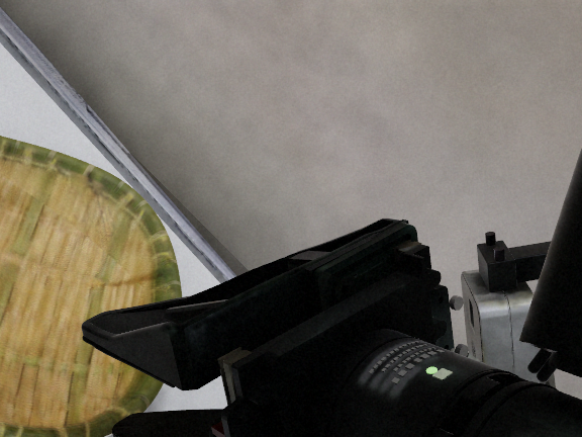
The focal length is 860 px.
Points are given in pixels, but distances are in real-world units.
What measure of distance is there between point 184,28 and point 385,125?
0.482ft

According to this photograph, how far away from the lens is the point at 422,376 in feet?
0.833

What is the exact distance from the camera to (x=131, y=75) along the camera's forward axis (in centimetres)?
56.7

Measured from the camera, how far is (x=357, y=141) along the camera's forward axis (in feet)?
1.570

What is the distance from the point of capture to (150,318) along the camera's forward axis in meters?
0.323

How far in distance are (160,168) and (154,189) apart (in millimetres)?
15

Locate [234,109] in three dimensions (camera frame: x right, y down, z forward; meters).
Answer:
(-0.034, -0.066, 0.524)

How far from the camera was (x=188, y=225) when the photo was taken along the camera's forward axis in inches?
22.72

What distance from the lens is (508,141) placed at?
42.5 centimetres

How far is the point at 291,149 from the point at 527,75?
15.3 cm

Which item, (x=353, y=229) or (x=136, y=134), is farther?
(x=136, y=134)

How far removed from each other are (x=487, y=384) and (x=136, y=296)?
237 millimetres

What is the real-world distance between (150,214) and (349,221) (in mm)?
115

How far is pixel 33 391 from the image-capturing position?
0.390 metres

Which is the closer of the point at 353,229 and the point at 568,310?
the point at 568,310

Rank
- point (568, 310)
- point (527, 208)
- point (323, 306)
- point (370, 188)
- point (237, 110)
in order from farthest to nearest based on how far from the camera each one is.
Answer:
point (237, 110) > point (370, 188) > point (527, 208) > point (323, 306) > point (568, 310)

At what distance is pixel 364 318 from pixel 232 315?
0.043m

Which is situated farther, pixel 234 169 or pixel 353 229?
pixel 234 169

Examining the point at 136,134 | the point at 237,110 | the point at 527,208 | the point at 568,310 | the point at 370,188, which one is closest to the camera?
the point at 568,310

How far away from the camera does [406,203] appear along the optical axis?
473 mm

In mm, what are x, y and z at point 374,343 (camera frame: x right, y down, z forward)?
(27, 40, 276)

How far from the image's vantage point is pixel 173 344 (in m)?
0.268

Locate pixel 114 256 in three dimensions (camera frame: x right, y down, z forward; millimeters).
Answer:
(-92, 20, 454)
